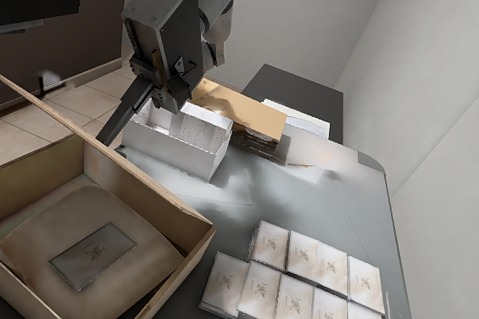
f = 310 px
The actual length of the card near (77,257) is close to 0.09 metres.
In camera coordinates, the puffy cream pouch near (153,249) has a depth of 0.41 metres.
